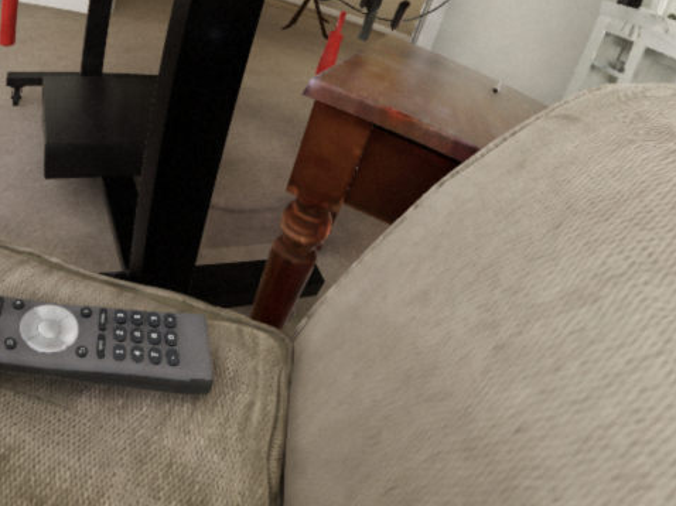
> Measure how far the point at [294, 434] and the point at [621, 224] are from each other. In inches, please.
Approx. 7.8 inches.
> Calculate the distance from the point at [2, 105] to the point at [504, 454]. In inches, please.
Approx. 66.1 inches.
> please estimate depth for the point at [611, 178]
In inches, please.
Approx. 5.8 inches.
